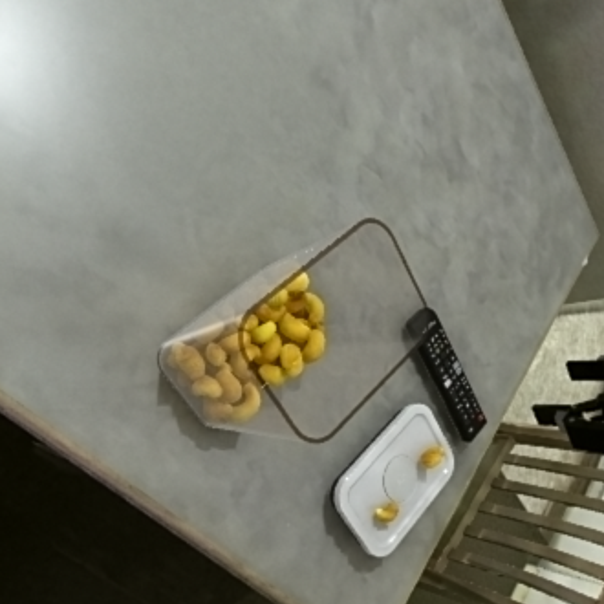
measured depth of the black remote control at (453, 394): 623 millimeters
depth at the spot at (522, 92): 809 millimeters
Distance (the black remote control at (453, 394), the clear container at (226, 394)): 331 millimeters
viewer distance to the white lid at (392, 462): 548 millimeters
closer to camera (the clear container at (226, 394) vs the spot at (335, 134)): the clear container at (226, 394)
